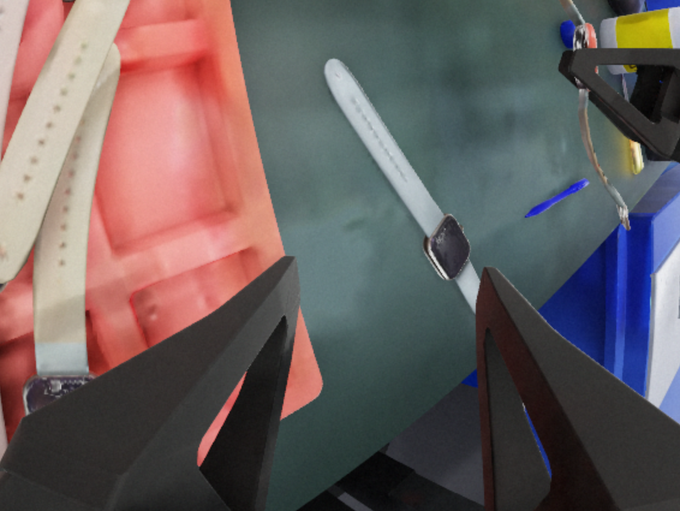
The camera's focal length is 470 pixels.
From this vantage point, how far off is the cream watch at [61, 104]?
~13.2 cm
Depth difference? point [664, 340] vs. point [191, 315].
~45.1 cm
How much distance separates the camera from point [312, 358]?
~22.7 cm
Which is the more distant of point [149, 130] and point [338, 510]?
point [338, 510]
